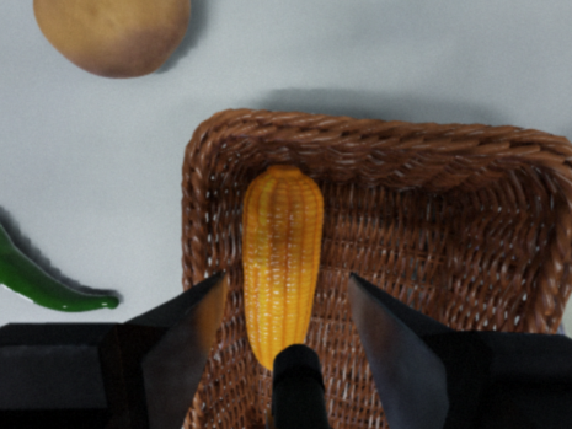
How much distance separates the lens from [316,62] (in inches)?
6.92

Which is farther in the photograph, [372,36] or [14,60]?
[14,60]

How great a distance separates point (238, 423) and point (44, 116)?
30.3 centimetres

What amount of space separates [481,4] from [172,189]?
243 millimetres

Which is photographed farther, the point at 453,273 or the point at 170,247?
the point at 170,247

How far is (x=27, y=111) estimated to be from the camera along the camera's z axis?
22.6 cm

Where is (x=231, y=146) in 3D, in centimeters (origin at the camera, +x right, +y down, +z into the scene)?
(-2.9, -3.7, 14.2)

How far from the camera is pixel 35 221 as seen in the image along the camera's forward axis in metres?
0.249

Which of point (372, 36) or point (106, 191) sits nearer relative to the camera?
point (372, 36)

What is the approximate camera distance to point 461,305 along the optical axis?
0.162 m

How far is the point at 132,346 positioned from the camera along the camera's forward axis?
0.059 meters

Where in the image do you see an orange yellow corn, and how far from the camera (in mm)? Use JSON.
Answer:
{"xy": [282, 215], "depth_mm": 135}

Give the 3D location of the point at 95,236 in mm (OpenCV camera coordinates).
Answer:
(-171, 20, 240)

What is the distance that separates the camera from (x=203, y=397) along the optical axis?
0.182m

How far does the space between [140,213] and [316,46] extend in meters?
0.190

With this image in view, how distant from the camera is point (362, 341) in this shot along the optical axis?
10.6 centimetres

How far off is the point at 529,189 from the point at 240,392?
0.756ft

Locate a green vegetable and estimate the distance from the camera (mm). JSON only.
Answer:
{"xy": [19, 273], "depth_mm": 235}

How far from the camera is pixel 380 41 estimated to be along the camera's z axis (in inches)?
6.54
